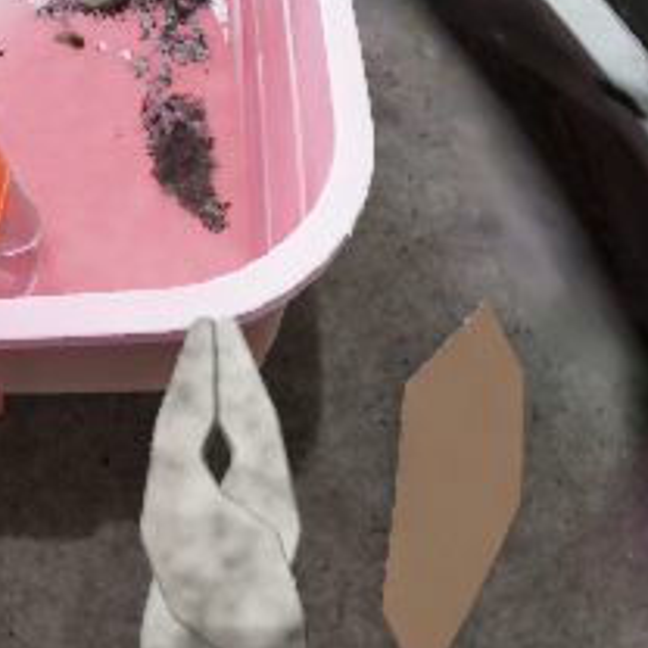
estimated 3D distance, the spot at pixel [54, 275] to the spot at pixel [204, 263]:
9.8 centimeters.
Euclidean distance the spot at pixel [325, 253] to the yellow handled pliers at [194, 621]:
9.8 centimeters.
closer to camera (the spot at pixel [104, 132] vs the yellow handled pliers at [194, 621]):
The yellow handled pliers at [194, 621].
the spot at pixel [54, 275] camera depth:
36.2 centimeters.
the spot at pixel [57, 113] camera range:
40.1 centimeters.
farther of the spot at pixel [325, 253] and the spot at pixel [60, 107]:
The spot at pixel [60, 107].
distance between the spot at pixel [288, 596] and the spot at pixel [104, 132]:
38.6 centimeters.
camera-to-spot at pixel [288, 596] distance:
9.5 centimeters.
